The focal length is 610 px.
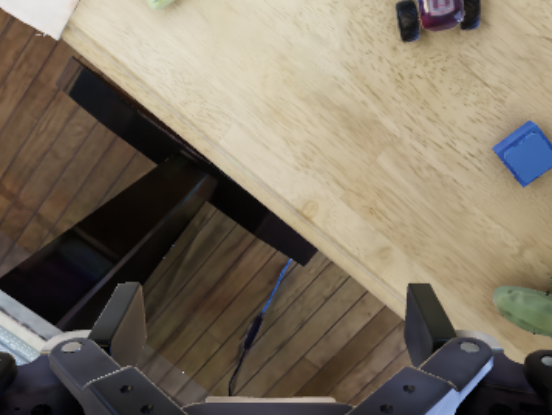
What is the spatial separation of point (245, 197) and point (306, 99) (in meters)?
0.86

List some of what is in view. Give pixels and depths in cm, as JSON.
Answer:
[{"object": "purple monster truck toy", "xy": [449, 0], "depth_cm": 37.4}, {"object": "blue toy brick", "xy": [529, 164], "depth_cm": 41.3}]

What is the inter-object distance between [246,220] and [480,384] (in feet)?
3.86

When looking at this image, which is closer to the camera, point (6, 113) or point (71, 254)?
point (71, 254)

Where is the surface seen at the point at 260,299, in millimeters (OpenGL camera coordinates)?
(-38, -229, -1513)

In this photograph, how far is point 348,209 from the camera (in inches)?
18.35

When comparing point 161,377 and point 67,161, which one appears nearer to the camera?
point 67,161

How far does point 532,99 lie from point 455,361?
0.33m

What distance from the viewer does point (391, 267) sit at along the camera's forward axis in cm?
47.5

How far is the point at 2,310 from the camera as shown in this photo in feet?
1.96

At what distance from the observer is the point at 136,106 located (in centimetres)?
129.3

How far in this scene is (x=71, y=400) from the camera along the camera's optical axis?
151 mm

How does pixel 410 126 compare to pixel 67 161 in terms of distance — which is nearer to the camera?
pixel 410 126

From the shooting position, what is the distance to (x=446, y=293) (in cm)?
47.4

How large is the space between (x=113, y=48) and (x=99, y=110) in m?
0.88

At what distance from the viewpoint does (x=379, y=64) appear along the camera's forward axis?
432 mm

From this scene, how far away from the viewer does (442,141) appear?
0.44 metres

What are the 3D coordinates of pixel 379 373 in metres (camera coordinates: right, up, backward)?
(0.261, -0.419, -1.526)
